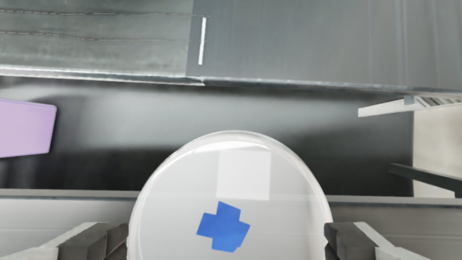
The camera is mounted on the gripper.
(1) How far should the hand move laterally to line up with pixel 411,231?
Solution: right: 9.1 centimetres
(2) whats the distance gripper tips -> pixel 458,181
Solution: 21.9 centimetres
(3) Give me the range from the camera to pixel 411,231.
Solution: 8.8 centimetres
